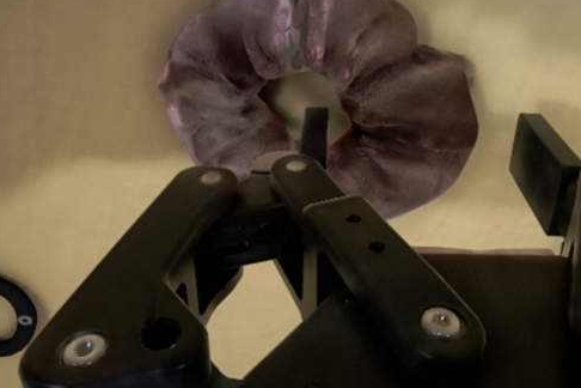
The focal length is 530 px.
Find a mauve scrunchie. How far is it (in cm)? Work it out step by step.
Pixel: (361, 43)
Edges: (171, 43), (478, 126)
Size in pixels = √((478 - 171)² + (126 - 43)²) = 318 px
Physical size ≈ 10.3 cm
Depth = focal length × physical size / size in pixels = 530 × 10.3 / 318 = 17.2 cm
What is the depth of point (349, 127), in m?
0.191
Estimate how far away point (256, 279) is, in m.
0.241
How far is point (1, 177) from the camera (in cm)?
20.6
